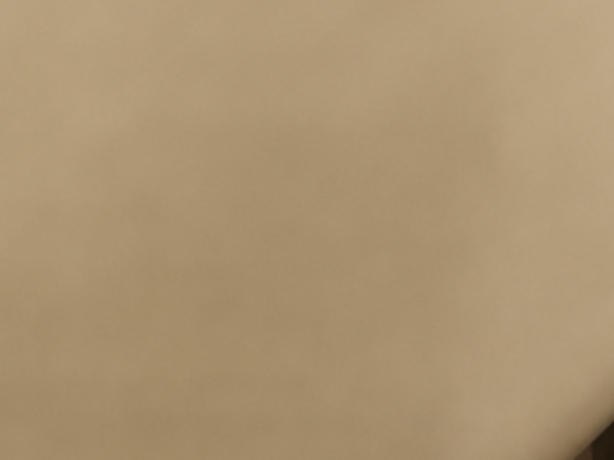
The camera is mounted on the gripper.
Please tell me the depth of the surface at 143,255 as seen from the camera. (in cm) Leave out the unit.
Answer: 6.0
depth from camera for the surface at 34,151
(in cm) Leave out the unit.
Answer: 5.9
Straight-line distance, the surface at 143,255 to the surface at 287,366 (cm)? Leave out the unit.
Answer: 1.0
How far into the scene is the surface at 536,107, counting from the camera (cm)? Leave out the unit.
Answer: 6.2
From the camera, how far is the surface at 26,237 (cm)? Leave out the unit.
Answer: 5.9
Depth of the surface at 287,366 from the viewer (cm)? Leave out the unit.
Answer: 6.1
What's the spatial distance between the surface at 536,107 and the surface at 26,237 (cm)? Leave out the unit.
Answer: 3.0
